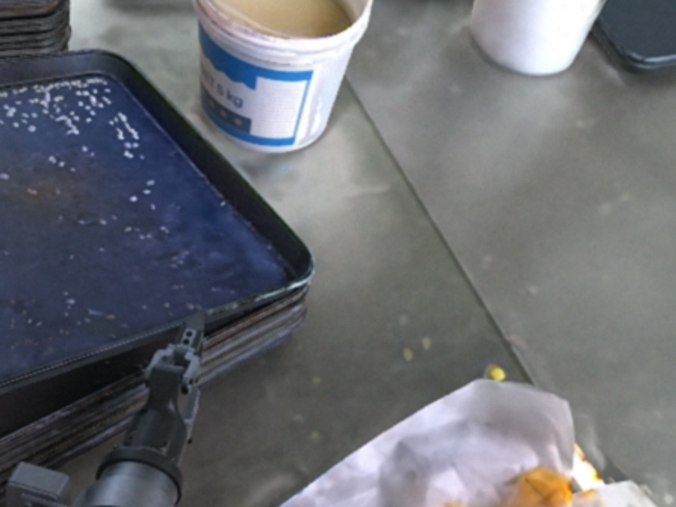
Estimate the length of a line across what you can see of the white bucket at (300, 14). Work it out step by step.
Physical span: about 17.4 cm
Edge pixels: (200, 54), (350, 54)
Span in pixels = 350 - 200 = 150 px
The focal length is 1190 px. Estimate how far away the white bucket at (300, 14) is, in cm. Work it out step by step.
Distance from the camera = focal length * physical span / span in pixels = 1190 * 17.4 / 150 = 138.0 cm
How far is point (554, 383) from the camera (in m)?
1.345
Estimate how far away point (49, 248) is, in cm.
111.7
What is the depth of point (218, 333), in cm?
114.2
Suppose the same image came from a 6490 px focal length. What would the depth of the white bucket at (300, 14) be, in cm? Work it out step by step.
Distance from the camera = focal length * physical span / span in pixels = 6490 * 17.4 / 150 = 752.8 cm
